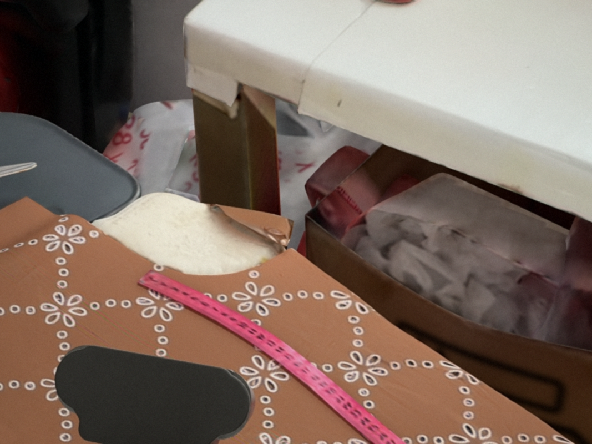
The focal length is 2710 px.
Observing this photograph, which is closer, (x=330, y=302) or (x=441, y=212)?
(x=330, y=302)

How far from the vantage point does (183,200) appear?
2.109 metres

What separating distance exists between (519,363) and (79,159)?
0.403m

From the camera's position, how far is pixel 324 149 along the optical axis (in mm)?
3049

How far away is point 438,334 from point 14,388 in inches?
18.56

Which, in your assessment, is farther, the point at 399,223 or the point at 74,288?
the point at 399,223

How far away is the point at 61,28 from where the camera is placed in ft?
9.056

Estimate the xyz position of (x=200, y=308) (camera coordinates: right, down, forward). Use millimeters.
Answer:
(-70, 64, 2002)

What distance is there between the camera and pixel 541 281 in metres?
2.309

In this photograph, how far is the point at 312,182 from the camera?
8.013 ft

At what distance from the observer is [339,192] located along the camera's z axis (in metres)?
2.370

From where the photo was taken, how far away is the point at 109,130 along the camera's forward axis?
11.265ft

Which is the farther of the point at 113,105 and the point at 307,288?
the point at 113,105

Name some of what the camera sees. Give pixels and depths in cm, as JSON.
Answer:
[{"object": "pink measuring tape", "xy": [236, 322], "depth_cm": 199.2}]

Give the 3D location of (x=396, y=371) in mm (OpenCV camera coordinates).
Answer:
(73, 108, 1962)

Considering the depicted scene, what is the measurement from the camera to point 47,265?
2037mm

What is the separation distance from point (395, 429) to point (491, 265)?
40.7 centimetres

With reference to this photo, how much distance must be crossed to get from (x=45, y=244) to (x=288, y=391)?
24.1cm
